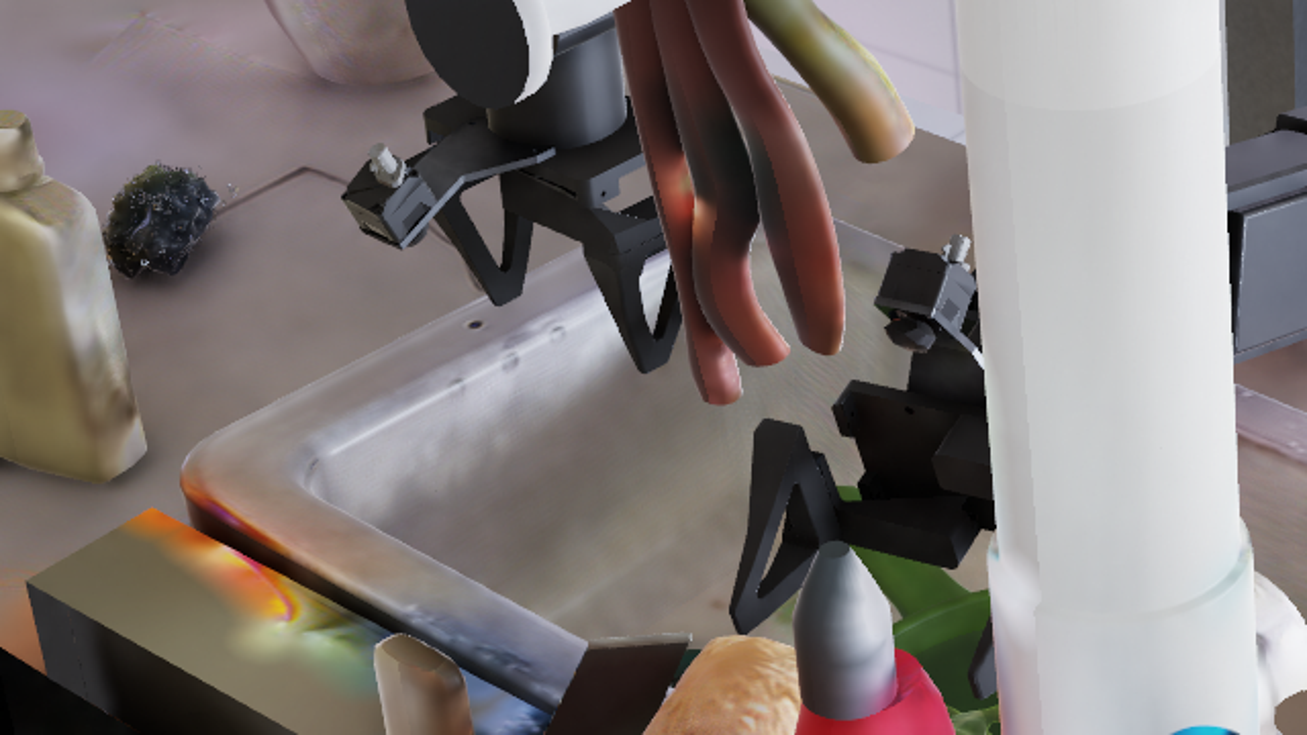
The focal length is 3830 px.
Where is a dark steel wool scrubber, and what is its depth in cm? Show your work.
Pixel: (141, 219)
Endpoints: (118, 193), (191, 246)
Apparent size = √((191 - 118)² + (246 - 193)²) = 90 px
Physical size ≈ 4.7 cm
Distance = focal length × physical size / apparent size = 3830 × 4.7 / 90 = 200.0 cm
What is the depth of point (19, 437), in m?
1.730
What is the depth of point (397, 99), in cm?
201.8
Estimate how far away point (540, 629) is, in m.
1.486
